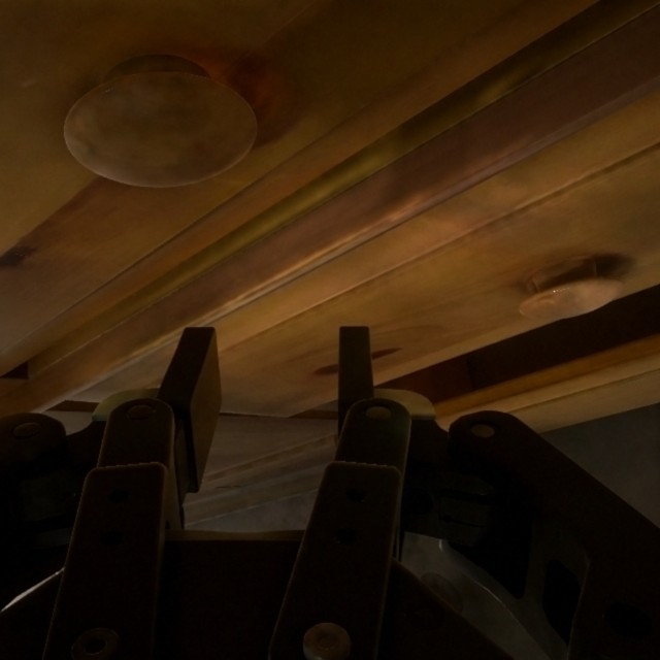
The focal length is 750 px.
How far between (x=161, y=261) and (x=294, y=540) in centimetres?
19.9

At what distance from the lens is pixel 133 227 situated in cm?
25.0

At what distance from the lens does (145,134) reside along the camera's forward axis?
0.168 metres

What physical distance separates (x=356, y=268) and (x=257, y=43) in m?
0.142

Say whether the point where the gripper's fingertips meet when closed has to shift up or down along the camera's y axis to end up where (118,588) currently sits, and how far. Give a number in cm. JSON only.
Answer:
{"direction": "down", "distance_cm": 2.3}

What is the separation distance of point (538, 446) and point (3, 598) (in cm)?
9.4

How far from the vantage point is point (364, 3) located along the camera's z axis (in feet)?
0.548

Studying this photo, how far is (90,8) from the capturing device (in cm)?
15.7

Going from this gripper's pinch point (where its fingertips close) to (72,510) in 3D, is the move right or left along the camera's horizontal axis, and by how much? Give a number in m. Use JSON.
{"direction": "left", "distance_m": 0.033}

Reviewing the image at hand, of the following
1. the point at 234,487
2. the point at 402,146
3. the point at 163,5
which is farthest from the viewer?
the point at 234,487

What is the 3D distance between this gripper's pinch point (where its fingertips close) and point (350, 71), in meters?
0.076

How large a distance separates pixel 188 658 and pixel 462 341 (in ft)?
1.110

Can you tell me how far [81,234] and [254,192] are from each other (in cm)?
5.9

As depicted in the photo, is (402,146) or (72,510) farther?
(402,146)

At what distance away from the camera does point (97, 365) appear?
0.368 metres

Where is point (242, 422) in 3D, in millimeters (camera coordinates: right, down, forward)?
(-71, 75, 615)

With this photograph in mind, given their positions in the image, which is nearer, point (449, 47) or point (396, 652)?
point (396, 652)

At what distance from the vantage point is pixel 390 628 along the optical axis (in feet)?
0.305

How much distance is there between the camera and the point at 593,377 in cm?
46.6

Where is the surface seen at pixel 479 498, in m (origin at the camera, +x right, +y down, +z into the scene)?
(0.026, 0.030, 0.132)

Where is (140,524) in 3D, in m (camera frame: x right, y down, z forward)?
(-0.026, 0.026, 0.102)

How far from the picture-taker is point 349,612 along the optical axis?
0.087m

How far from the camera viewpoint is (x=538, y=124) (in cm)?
21.8

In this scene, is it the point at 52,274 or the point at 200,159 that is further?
the point at 52,274

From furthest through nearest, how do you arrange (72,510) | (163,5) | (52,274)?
(52,274) → (163,5) → (72,510)

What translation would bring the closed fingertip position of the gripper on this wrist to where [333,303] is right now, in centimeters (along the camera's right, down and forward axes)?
(1.4, -2.0, 14.7)

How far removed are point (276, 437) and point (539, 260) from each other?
48.0cm
